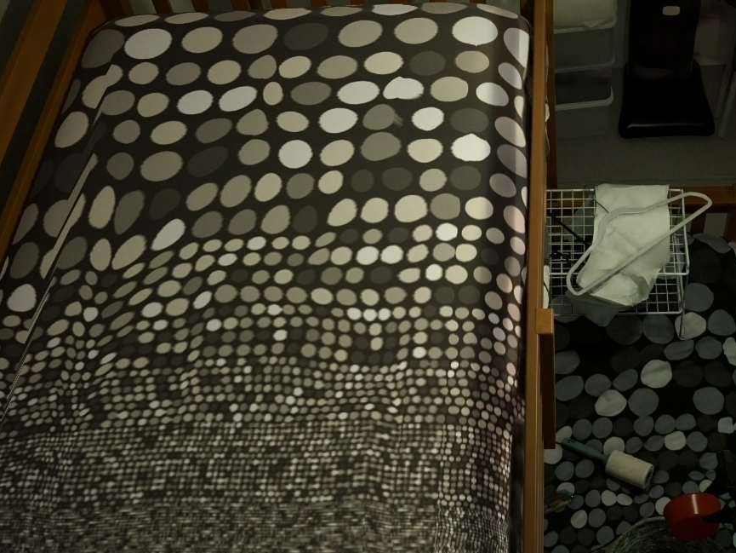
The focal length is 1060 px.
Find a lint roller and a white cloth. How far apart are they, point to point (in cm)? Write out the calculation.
Lint roller: at (643, 475), depth ≈ 252.8 cm
White cloth: at (636, 281), depth ≈ 251.9 cm
Difference in the image plane ≈ 46.2 cm
Depth difference = 252.8 - 251.9 = 0.9 cm
Total distance = √(difference in the image plane² + depth difference²) = √(46.2² + 0.9²) = 46.2 cm
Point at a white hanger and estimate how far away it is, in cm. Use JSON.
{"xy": [602, 229], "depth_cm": 255.7}
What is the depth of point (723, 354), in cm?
279.3
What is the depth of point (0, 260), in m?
1.976
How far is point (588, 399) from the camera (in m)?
2.718
